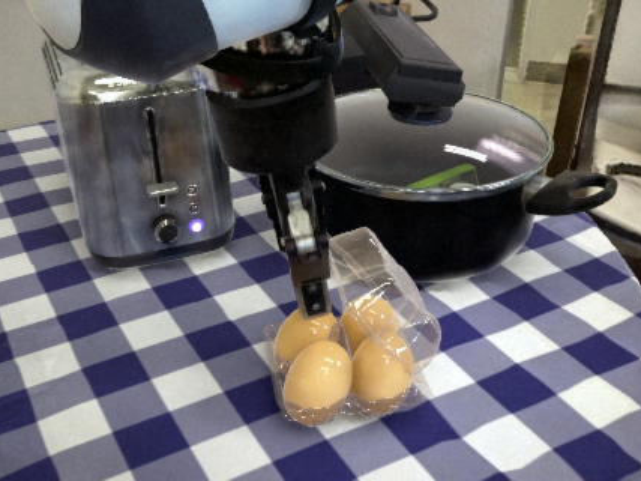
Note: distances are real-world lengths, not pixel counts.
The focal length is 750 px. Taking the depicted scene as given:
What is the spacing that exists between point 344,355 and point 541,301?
0.24 metres

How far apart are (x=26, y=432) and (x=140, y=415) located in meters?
0.08

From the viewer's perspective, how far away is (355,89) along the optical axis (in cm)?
124.8

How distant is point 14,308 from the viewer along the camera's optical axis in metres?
0.66

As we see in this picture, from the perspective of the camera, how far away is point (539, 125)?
729mm

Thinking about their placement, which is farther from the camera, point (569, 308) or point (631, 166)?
point (631, 166)

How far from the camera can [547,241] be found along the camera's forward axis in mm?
758

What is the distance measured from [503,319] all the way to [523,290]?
5.0cm

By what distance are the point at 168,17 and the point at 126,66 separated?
3.0 centimetres

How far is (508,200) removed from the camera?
64.6cm

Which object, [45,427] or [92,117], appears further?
[92,117]

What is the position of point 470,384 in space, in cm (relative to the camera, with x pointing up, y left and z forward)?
(-11.1, -11.6, 57.8)

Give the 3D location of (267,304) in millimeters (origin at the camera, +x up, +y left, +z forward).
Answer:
(-57, 47, 666)

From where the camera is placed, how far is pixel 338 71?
1.397 feet

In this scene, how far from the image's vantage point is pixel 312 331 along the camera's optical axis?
21.51 inches

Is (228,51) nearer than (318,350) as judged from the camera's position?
Yes

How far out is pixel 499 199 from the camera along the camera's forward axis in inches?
25.15
